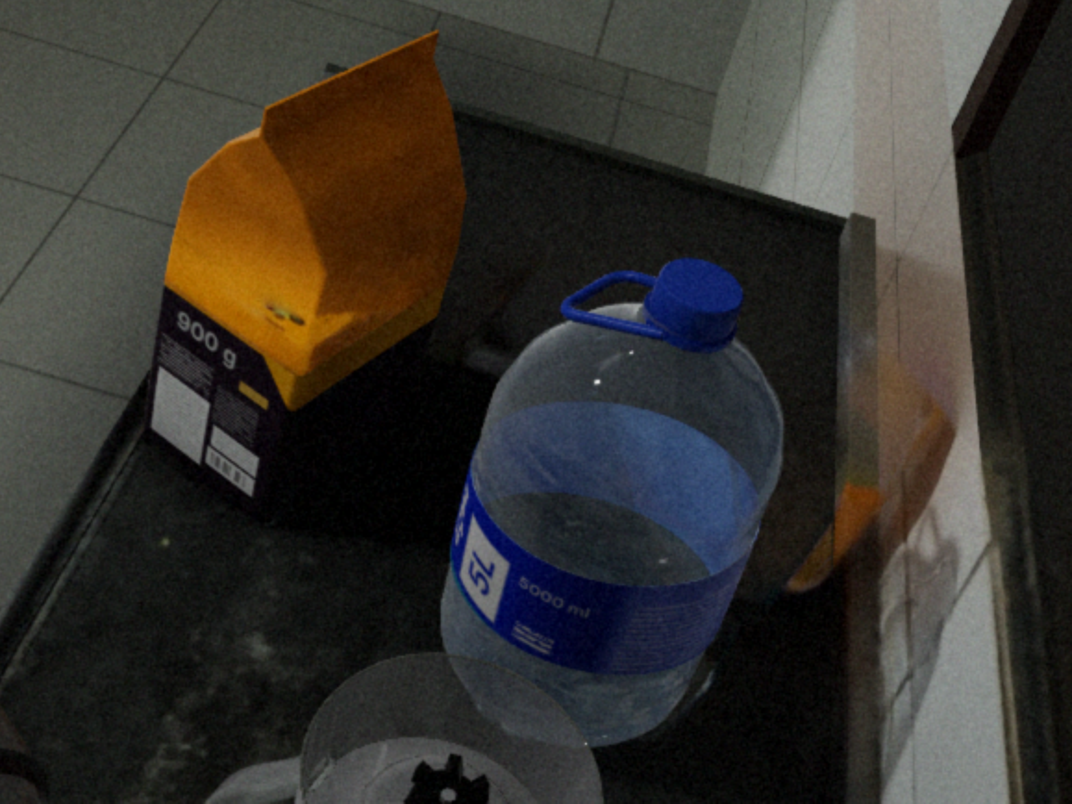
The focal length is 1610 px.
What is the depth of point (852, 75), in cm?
184.8
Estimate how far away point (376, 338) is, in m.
1.044
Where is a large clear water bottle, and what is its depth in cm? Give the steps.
Position in the image: (647, 423)
Edges: (474, 451), (745, 562)
Apparent size = √((745 - 474)² + (562 - 451)²) = 293 px
Physical size ≈ 16.6 cm
Distance = focal length · physical size / apparent size = 1610 · 16.6 / 293 = 91.2 cm
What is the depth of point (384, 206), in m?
0.976
